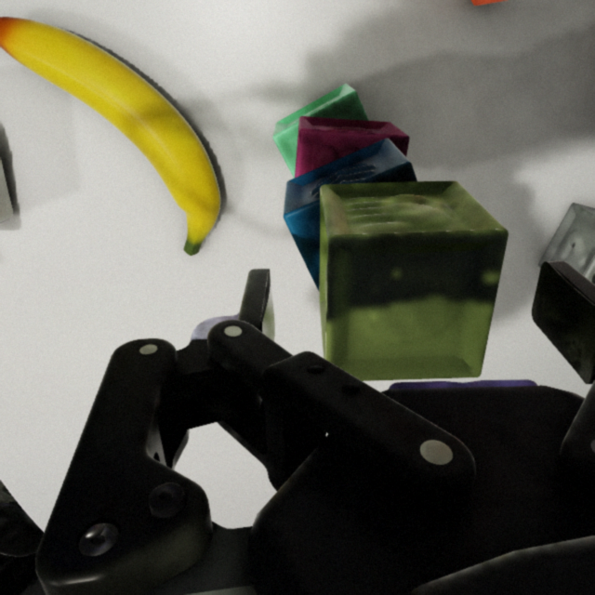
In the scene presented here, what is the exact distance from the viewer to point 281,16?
0.304m

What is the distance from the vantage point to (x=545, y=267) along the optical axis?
0.499 feet

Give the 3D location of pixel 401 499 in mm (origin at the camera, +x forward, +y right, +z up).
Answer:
(75, 16, -31)

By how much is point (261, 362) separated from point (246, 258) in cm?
28.3

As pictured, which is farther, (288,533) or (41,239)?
(41,239)

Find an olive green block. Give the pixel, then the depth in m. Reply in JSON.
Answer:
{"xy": [412, 254], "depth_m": 0.150}

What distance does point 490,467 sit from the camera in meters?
0.080

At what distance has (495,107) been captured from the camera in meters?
0.329

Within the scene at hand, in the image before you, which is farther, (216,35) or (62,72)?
(216,35)

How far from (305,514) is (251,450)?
4.2 centimetres

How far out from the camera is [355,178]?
20.9cm

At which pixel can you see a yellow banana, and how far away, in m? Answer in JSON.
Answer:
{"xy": [202, 205], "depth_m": 0.330}

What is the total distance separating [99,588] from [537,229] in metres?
0.381

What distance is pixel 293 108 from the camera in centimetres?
32.9

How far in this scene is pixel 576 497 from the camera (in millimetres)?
74

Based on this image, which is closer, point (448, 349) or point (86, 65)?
point (448, 349)

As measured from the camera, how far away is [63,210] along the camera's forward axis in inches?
14.29

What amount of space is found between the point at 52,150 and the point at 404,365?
0.988ft

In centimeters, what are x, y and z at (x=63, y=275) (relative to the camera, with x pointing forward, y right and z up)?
(38.8, -18.7, 1.7)
